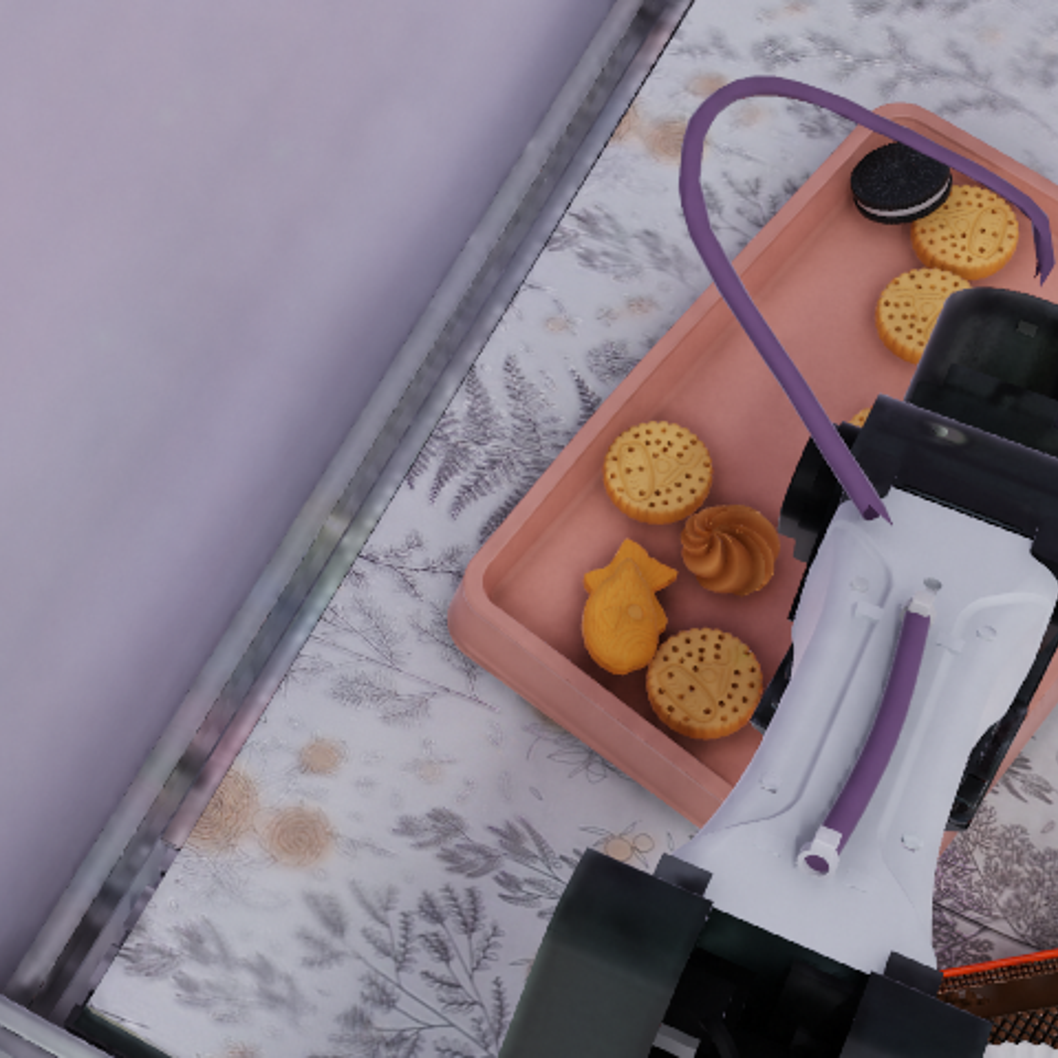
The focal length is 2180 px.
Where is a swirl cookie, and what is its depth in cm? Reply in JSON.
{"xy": [713, 543], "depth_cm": 95.9}
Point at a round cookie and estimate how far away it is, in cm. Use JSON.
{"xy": [966, 247], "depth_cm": 102.2}
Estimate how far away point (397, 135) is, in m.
0.990
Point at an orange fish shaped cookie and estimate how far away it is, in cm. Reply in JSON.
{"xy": [627, 631], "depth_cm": 93.9}
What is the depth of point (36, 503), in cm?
80.9
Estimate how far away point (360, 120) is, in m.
0.941
